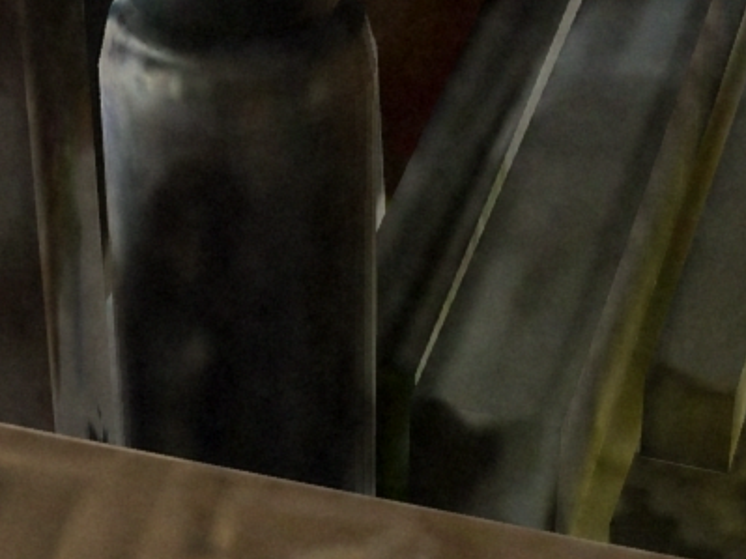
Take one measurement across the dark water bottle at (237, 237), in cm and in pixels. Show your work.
Actual size: about 7.0 cm
Endpoints: (108, 237), (375, 237)
Size in the image = 375 - 108 = 267 px
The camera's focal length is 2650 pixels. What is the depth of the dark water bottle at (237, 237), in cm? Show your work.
Distance from the camera = focal length * actual size / size in the image = 2650 * 7.0 / 267 = 69.5 cm
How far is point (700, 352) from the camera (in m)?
0.787
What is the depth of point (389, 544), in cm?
34.1
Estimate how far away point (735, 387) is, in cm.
77.2
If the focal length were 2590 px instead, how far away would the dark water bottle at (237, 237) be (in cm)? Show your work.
Distance from the camera = focal length * actual size / size in the image = 2590 * 7.0 / 267 = 67.9 cm
